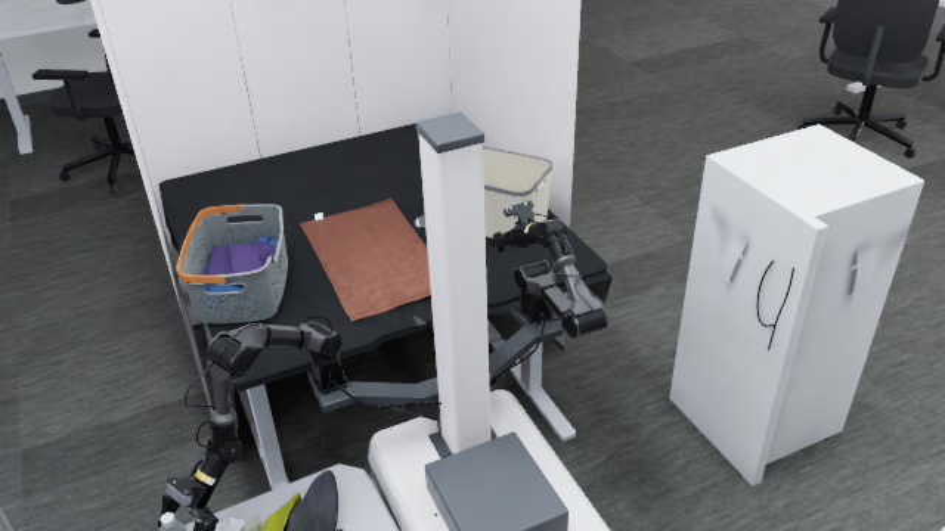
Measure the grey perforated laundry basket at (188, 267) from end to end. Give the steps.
Actual span ~ 34.1 cm
Edges: (177, 264), (287, 264)
Span in the image = 287 - 177 = 110 px
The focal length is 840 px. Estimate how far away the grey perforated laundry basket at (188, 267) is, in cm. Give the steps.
Depth = focal length * actual span / span in the image = 840 * 34.1 / 110 = 260.4 cm
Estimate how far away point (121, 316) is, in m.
3.71
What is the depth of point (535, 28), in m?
2.84
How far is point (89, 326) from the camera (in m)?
3.65
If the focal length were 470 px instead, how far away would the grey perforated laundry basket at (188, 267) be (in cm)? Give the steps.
Depth = focal length * actual span / span in the image = 470 * 34.1 / 110 = 145.7 cm
